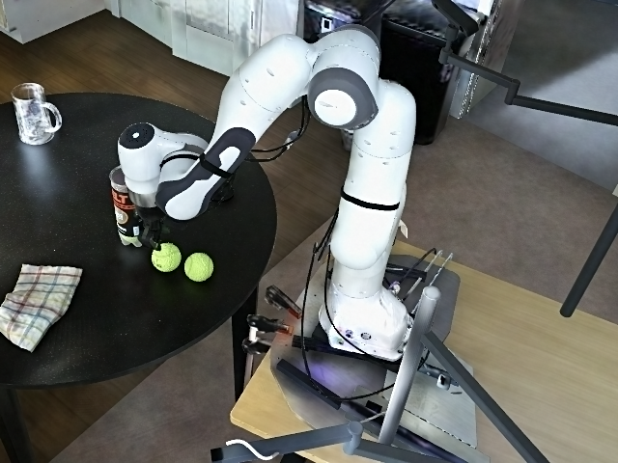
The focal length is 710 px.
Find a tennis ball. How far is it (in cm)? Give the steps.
Pixel: (172, 256)
Opposite edges: (155, 266), (178, 249)
Size in the image = √((178 - 155)² + (266 - 249)²) = 29 px
True size ≈ 6.6 cm
Depth = focal length · true size / size in the image = 710 · 6.6 / 29 = 161.6 cm
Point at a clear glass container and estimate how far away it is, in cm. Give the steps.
Pixel: (38, 131)
Opposite edges: (32, 83), (43, 143)
Size in the image = √((43 - 32)² + (143 - 83)²) = 61 px
True size ≈ 16.8 cm
Depth = focal length · true size / size in the image = 710 · 16.8 / 61 = 195.5 cm
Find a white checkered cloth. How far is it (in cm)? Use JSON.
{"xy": [34, 318], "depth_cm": 155.1}
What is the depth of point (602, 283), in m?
2.90
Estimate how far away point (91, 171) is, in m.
1.96
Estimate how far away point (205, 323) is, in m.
1.63
